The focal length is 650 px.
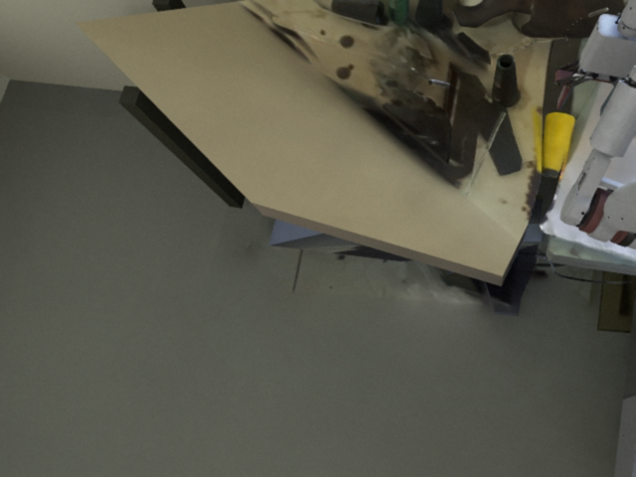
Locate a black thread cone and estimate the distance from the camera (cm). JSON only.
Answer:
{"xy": [500, 93], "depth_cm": 121.7}

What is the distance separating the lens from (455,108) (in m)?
1.27

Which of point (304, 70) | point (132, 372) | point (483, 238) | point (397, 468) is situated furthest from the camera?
point (132, 372)

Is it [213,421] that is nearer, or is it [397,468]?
[397,468]

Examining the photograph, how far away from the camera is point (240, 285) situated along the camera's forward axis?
6.885 feet

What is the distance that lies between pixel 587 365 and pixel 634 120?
1067 mm

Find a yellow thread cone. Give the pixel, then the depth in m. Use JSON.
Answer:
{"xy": [551, 157], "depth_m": 1.197}

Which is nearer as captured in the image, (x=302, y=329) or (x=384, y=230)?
(x=384, y=230)

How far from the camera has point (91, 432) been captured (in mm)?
2072

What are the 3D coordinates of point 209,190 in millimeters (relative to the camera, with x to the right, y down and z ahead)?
(-372, -165, 2230)

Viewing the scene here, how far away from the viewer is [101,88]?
2.47 m

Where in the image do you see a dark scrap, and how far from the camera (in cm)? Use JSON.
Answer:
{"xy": [508, 154], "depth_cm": 121.7}

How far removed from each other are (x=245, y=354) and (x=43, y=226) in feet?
3.03

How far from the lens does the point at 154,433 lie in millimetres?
2022

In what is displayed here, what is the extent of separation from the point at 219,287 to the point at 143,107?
74.3 centimetres

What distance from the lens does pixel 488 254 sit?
1.17m

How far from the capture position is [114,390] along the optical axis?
2.10 m

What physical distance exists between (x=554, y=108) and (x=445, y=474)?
3.495 ft

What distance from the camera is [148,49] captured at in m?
1.50

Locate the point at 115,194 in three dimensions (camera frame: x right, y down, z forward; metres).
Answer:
(-0.718, -0.157, 2.315)
